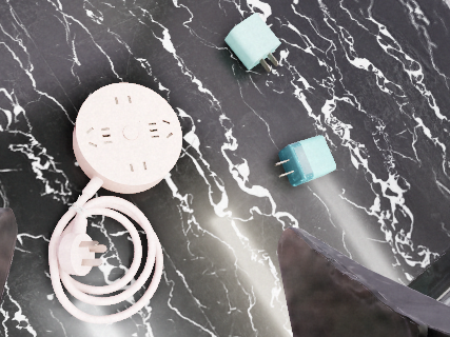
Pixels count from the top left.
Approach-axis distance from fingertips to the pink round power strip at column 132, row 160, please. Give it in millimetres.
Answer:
roughly 212 mm
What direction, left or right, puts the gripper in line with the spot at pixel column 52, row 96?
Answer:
left
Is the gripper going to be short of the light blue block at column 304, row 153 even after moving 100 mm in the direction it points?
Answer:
yes
